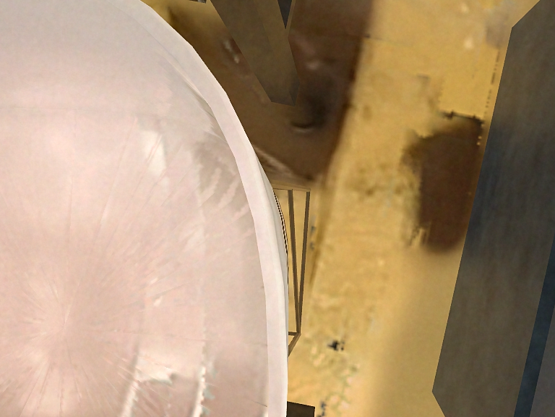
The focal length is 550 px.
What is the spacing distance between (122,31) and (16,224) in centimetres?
21.3

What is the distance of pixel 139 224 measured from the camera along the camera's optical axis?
0.322 metres

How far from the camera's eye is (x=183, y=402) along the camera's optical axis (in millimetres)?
321

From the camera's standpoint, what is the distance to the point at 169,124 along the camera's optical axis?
12.60 inches

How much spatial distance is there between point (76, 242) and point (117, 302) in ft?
0.141

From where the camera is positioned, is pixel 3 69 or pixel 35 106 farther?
pixel 35 106

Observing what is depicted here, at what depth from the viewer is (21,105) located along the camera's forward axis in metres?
0.322

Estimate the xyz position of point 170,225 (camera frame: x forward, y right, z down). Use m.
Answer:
(0.321, -0.062, 0.010)

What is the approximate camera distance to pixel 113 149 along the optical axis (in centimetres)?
32.4

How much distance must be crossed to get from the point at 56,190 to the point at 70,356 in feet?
0.321

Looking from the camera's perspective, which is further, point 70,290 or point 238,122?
point 70,290

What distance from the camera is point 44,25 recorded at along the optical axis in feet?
0.604

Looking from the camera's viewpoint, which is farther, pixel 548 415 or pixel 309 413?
pixel 309 413

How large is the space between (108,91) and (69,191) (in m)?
0.082

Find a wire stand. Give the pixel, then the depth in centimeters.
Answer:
(293, 186), 63.3 centimeters

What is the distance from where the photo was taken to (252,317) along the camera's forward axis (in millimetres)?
316

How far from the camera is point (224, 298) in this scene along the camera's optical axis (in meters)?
0.318

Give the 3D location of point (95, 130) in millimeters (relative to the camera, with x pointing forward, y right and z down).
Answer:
(324, -106, -45)
